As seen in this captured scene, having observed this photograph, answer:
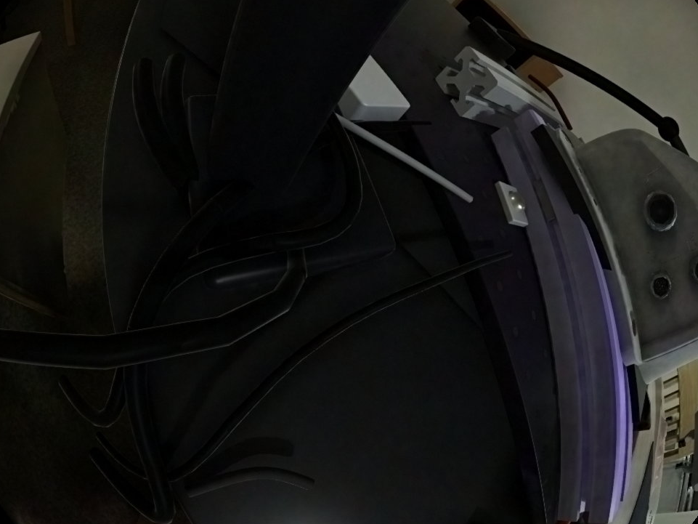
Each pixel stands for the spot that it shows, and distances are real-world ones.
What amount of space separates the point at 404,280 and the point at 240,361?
0.07 m

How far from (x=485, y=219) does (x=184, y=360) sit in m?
0.15

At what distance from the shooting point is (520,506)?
111 millimetres

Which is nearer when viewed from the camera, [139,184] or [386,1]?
[386,1]

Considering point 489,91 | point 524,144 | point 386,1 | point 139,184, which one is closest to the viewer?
point 386,1

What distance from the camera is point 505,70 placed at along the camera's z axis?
0.594 feet

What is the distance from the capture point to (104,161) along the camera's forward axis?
0.260 ft

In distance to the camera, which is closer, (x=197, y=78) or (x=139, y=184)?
(x=139, y=184)

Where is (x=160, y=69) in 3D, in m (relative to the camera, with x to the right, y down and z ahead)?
(-0.091, -0.092, 0.101)

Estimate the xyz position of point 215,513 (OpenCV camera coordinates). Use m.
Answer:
(-0.041, 0.077, 0.061)

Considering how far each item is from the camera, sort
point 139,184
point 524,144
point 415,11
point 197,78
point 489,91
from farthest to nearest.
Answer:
point 415,11, point 524,144, point 489,91, point 197,78, point 139,184

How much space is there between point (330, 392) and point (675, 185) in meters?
0.22

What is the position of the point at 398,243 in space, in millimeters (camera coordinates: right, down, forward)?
(22, -8, 129)

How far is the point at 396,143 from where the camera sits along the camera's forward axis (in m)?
0.15

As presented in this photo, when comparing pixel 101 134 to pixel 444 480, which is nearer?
pixel 444 480

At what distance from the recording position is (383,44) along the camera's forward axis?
0.572 ft

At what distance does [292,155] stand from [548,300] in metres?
0.16

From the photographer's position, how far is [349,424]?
92 millimetres

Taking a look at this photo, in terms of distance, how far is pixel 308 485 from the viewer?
0.07 meters

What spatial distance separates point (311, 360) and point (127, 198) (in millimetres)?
85

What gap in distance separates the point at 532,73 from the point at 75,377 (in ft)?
6.75

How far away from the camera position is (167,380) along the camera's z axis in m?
0.07

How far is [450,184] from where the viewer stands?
0.412ft
